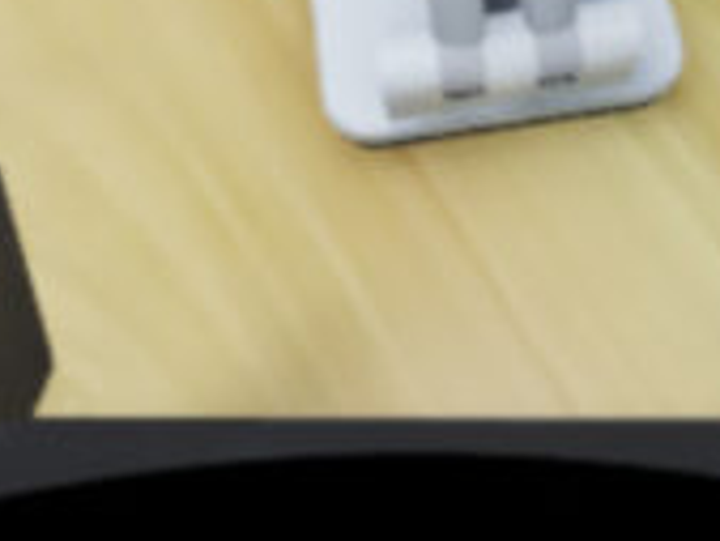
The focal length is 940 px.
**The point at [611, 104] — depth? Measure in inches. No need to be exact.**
6 in, roughly.

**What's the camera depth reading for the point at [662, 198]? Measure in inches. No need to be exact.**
Looks like 6 in.

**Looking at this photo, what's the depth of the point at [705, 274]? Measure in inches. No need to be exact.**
Roughly 6 in.

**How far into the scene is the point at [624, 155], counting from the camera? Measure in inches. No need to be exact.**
Looks like 7 in.

